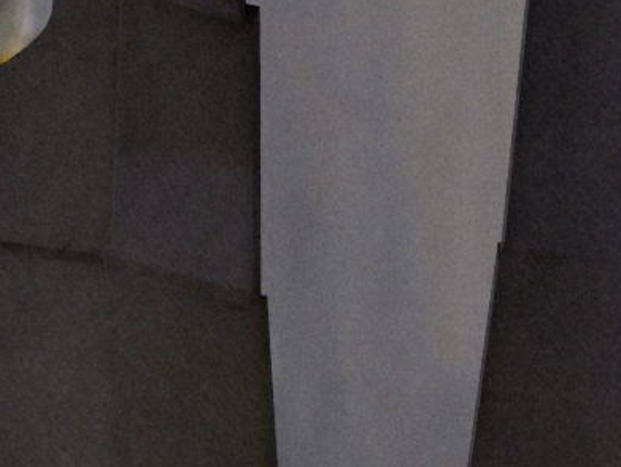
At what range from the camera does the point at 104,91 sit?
0.804 metres

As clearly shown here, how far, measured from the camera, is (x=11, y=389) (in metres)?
0.843

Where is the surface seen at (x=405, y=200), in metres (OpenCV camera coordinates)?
(0.031, -0.011, 0.933)

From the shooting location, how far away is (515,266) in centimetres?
78.8

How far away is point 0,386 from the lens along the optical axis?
0.844 m

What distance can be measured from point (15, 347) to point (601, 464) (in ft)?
0.573

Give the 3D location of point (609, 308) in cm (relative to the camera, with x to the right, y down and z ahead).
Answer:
(8.3, 2.1, 78.8)

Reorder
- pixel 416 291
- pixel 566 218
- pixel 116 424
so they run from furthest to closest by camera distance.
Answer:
1. pixel 416 291
2. pixel 116 424
3. pixel 566 218

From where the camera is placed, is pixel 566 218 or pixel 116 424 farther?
pixel 116 424

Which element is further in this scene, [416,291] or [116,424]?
[416,291]

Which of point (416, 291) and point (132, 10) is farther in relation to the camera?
point (416, 291)

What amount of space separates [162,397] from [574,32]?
6.57 inches

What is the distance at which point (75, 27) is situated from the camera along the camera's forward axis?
80.0cm

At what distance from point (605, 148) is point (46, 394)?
187 mm

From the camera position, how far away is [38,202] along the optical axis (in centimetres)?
81.8

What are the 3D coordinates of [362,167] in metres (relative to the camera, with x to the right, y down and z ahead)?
(0.017, -0.022, 0.933)

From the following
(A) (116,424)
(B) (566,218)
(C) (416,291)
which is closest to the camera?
(B) (566,218)

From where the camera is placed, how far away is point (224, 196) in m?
0.792

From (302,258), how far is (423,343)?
1.94 inches

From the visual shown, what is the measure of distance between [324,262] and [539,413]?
0.157m

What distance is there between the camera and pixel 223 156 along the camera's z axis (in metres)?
0.789

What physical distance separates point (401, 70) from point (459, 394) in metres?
0.112

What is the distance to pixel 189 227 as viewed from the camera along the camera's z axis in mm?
801
